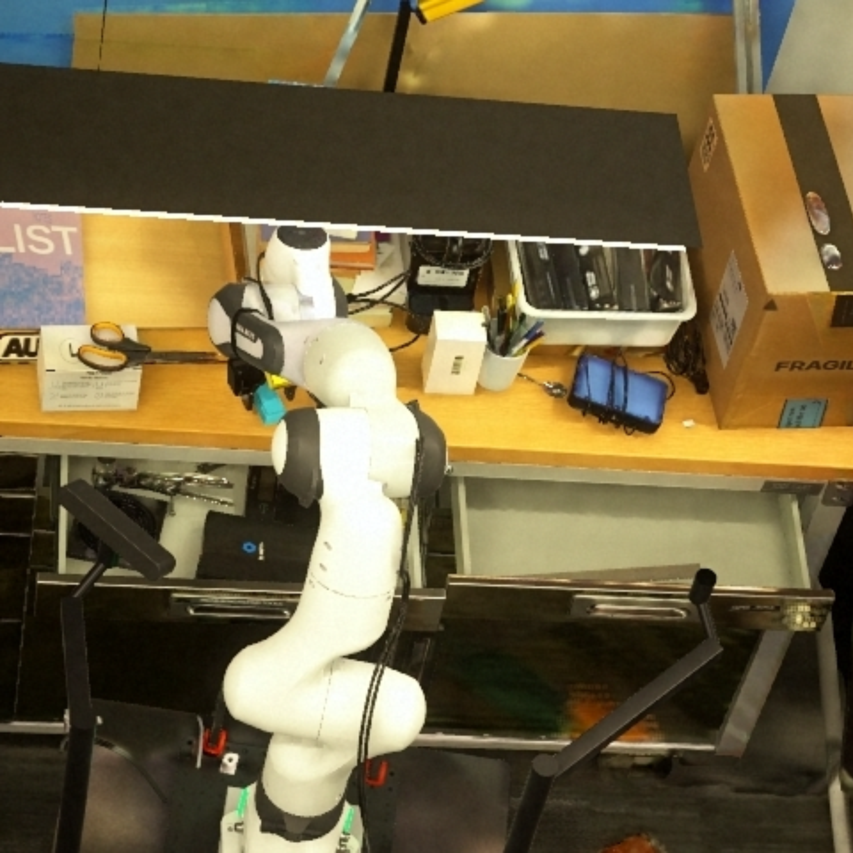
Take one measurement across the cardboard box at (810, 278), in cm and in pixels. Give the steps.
Real span ≈ 49.5 cm
Edges: (807, 94), (814, 428)
Span in pixels = √((814 − 807)² + (428 − 94)²) = 334 px
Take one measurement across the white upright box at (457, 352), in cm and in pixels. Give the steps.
Real span ≈ 9.0 cm
Edges: (424, 349), (483, 355)
Span in pixels = √((483 − 424)² + (355 − 349)²) = 59 px
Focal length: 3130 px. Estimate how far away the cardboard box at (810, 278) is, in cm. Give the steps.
Depth = focal length × real span ÷ span in pixels = 3130 × 49.5 ÷ 334 = 463.9 cm
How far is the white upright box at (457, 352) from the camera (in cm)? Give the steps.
Depth = focal length × real span ÷ span in pixels = 3130 × 9.0 ÷ 59 = 477.5 cm
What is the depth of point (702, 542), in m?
4.687
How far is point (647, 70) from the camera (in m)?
5.047
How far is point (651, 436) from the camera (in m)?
4.594
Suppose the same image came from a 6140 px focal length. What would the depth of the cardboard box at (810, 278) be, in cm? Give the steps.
Depth = focal length × real span ÷ span in pixels = 6140 × 49.5 ÷ 334 = 910.0 cm
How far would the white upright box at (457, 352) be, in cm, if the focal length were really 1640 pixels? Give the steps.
Depth = focal length × real span ÷ span in pixels = 1640 × 9.0 ÷ 59 = 250.2 cm
